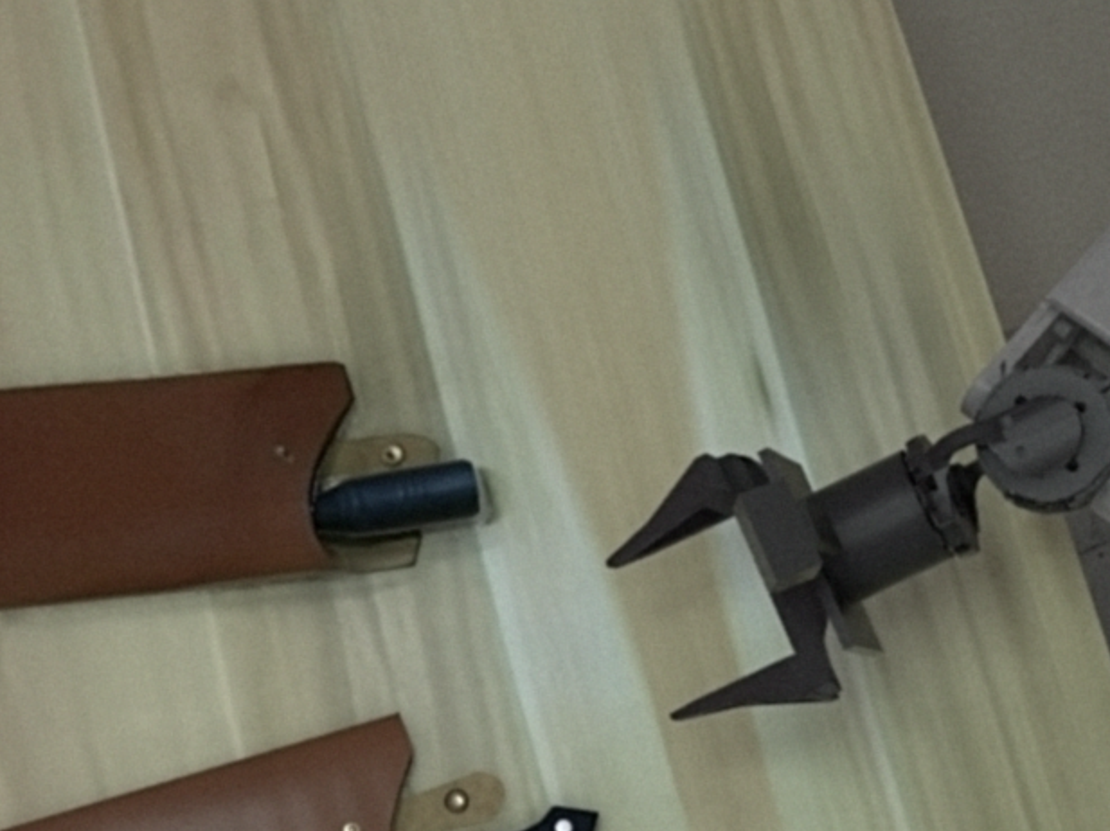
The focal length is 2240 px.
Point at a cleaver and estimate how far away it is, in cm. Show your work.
Location: (434, 488)
Edges: (313, 514), (480, 486)
Apparent size = √((480 - 313)² + (514 - 486)²) = 169 px
Real size ≈ 8.5 cm
Depth = focal length · real size / apparent size = 2240 · 8.5 / 169 = 112.7 cm
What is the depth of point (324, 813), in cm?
110.5
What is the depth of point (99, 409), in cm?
115.2
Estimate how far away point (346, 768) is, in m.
1.114
